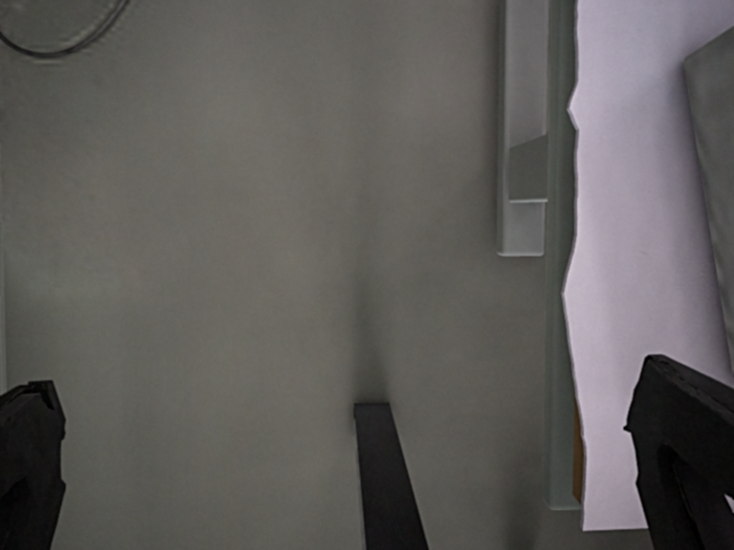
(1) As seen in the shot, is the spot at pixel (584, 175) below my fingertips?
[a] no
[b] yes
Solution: a
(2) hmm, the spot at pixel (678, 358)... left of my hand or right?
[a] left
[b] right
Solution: b
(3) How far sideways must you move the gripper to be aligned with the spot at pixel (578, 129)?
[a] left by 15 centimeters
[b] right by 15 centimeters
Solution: b
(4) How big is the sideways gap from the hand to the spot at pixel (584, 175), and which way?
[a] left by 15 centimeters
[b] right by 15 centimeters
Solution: b
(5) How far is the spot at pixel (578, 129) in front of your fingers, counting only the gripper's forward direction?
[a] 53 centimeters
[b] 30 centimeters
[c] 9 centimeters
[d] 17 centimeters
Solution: b
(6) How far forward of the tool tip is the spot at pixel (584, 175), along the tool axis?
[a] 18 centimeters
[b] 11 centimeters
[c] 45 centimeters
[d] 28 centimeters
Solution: d
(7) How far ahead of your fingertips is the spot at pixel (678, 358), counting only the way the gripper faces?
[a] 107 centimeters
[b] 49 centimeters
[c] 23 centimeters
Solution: c
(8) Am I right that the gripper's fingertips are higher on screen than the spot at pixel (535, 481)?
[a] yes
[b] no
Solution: a
